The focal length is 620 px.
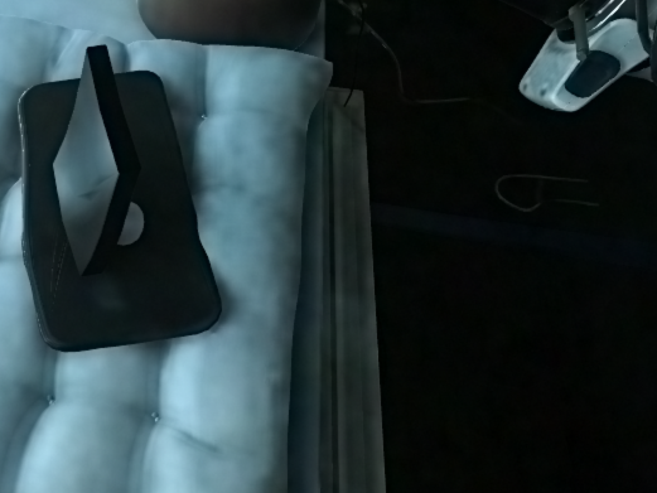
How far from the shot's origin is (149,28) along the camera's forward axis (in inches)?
19.17

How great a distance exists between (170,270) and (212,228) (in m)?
0.035

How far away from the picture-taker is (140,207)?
363mm

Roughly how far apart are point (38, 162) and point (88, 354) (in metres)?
0.127

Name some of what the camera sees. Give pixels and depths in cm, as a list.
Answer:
- black phone dock [92, 175]: 30.0 cm

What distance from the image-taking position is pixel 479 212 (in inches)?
59.90

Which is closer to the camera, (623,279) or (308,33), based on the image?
(308,33)

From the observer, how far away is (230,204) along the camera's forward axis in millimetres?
377

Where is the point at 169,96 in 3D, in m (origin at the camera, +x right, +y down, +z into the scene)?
(-0.114, -0.107, 0.419)

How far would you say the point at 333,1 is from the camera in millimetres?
1745

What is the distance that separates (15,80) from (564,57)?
1.250 feet

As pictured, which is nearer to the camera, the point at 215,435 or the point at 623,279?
the point at 215,435

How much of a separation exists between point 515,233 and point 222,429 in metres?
1.271

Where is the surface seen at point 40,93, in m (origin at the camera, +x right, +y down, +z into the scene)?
(-0.194, -0.102, 0.377)

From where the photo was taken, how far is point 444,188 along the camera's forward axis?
1530mm

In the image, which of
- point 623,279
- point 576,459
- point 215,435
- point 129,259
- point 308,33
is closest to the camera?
point 215,435

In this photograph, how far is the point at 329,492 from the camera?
58.3cm

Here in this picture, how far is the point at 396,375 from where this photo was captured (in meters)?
1.300
